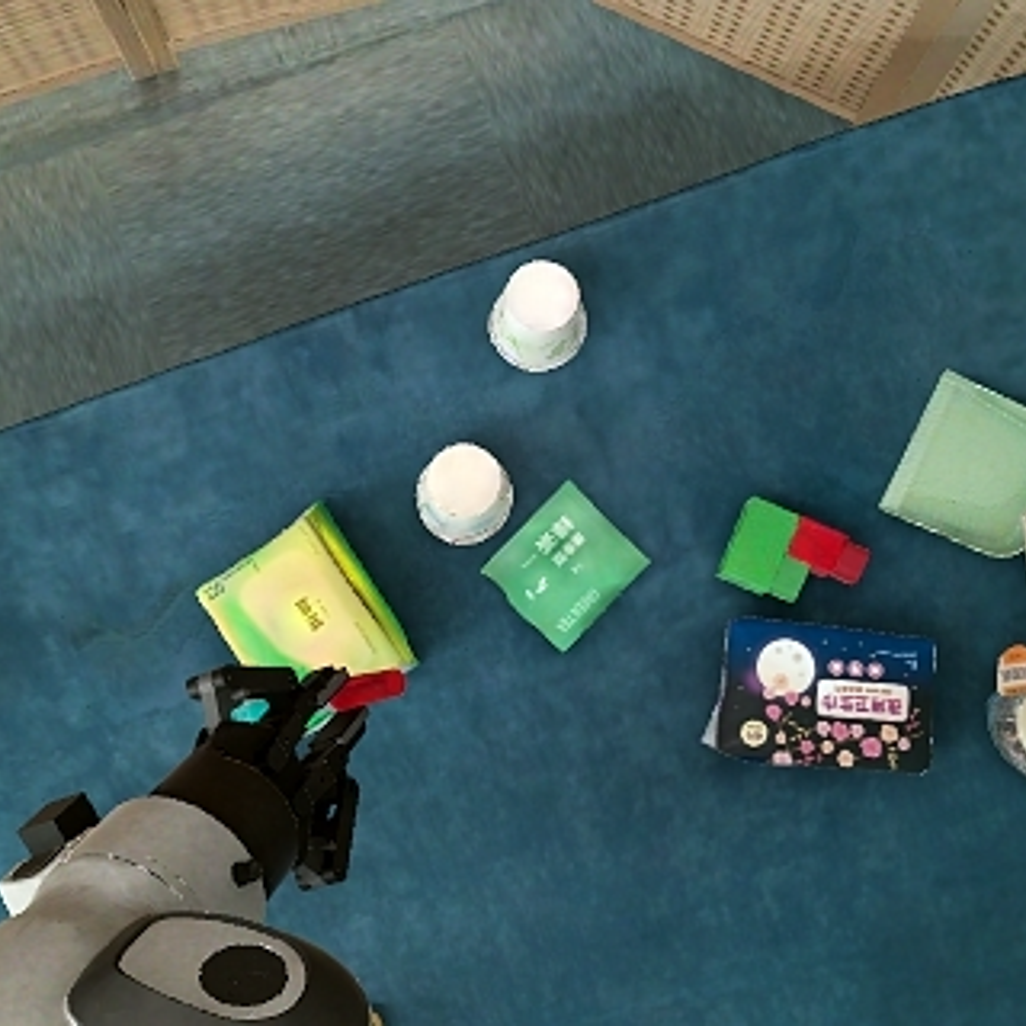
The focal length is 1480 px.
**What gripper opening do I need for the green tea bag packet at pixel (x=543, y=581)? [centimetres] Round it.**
Roughly 10 cm

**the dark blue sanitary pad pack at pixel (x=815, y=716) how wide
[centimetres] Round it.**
Roughly 10 cm

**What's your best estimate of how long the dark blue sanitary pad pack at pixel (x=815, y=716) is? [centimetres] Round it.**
Roughly 15 cm

